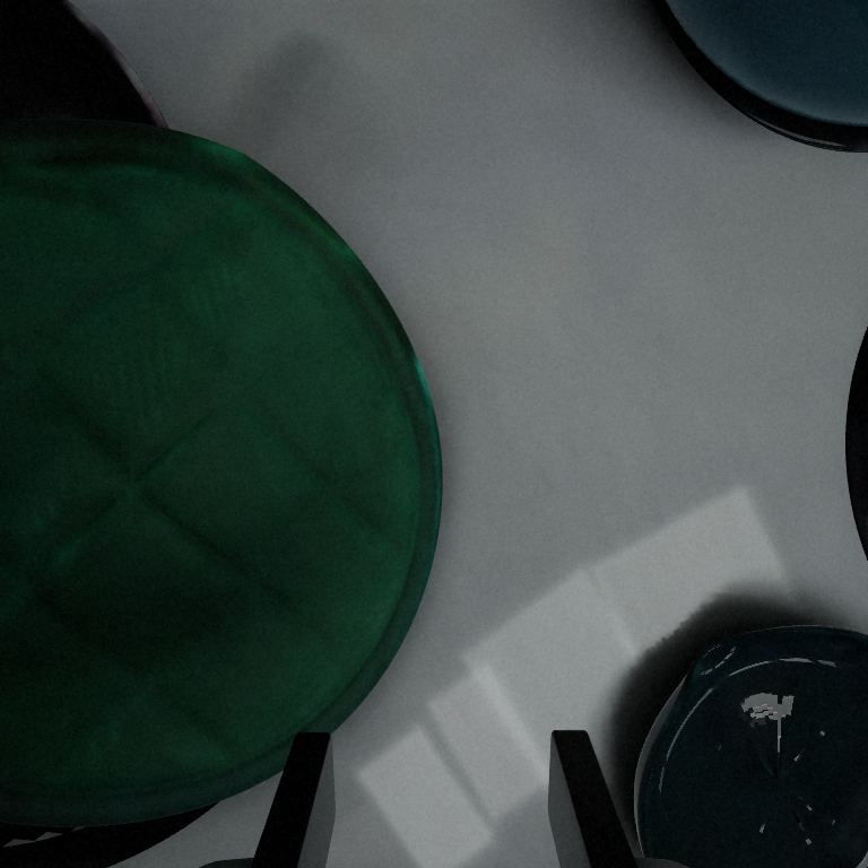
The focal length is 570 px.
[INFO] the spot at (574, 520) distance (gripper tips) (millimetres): 120
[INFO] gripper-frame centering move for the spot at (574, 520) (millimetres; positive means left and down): -53, -16
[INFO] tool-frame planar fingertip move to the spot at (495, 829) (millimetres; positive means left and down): -21, 94
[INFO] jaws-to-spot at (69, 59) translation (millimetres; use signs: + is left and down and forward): 114, -172, 91
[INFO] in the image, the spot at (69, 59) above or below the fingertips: above
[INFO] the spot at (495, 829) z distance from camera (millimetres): 213
